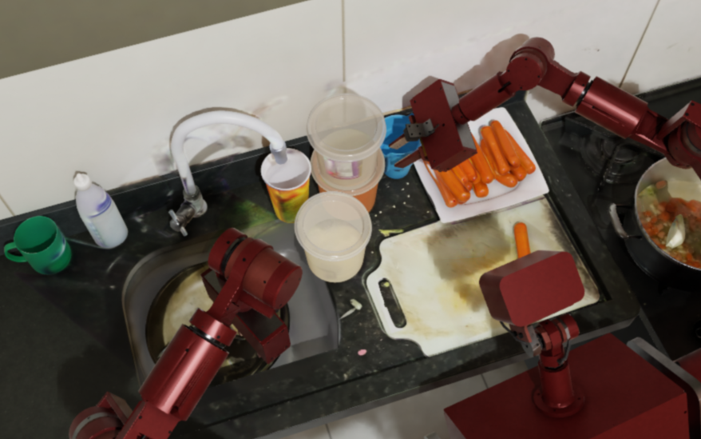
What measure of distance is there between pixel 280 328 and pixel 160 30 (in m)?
0.484

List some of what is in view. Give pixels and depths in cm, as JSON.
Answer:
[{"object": "sausage", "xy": [489, 137], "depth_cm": 156.7}, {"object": "white detergent bottle", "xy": [98, 221], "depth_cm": 141.2}, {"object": "metal pot", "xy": [655, 265], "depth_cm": 148.0}]

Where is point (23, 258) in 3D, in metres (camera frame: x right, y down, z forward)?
(-0.609, 0.073, 1.457)

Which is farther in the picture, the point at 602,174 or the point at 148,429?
the point at 602,174

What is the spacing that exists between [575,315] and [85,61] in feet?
3.025

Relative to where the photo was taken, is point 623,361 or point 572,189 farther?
point 572,189

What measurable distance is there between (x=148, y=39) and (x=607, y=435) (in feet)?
2.820

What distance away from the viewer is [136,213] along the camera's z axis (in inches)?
60.08

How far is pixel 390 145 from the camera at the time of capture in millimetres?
1467

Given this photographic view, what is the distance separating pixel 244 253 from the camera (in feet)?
3.034

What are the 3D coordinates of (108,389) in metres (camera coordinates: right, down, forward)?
(-0.419, 0.295, 1.362)

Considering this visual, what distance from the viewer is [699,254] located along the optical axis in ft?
4.987

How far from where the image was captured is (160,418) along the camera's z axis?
35.86 inches

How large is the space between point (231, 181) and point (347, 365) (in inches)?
16.94

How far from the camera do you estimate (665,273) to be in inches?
58.10

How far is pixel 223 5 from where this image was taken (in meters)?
1.179

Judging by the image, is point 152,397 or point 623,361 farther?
point 623,361

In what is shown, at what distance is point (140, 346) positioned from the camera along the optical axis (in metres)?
1.485
